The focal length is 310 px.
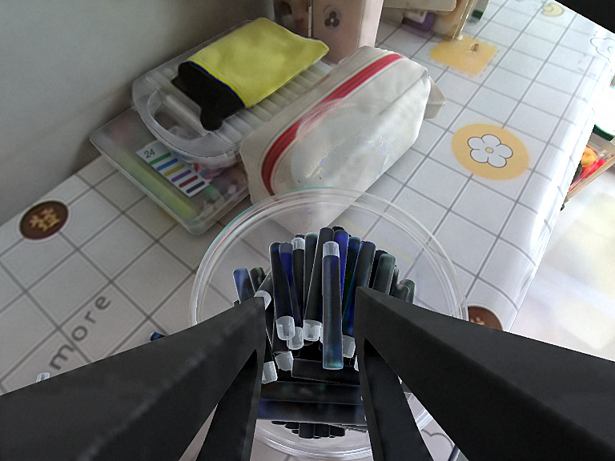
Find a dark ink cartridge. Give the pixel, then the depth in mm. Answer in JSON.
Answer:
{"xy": [329, 331], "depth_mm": 117}

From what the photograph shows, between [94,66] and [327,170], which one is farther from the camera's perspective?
[94,66]

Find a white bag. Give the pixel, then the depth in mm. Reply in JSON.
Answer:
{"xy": [357, 124], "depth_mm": 245}

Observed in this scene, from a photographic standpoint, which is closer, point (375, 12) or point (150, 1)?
point (150, 1)

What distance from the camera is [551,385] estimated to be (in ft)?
0.077

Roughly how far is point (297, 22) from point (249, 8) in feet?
0.207

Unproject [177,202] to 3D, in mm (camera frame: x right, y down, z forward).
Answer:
(-113, -24, 270)

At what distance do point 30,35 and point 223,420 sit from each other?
0.319 metres

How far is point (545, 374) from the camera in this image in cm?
2.5

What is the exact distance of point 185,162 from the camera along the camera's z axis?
0.292 metres

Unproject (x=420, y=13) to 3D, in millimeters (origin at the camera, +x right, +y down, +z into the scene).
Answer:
(155, -299, 427)

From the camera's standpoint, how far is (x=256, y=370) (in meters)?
0.072

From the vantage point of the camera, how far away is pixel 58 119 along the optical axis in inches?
11.06

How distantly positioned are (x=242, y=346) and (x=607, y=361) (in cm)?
5.0

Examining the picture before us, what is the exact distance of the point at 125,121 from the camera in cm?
31.7

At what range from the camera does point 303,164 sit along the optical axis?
22.8 cm

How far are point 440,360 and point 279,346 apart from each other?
10.2 centimetres

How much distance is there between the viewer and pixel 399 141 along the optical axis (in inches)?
11.57

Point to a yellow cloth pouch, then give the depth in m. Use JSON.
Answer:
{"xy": [260, 50], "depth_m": 0.302}

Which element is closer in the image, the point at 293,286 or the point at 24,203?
the point at 293,286
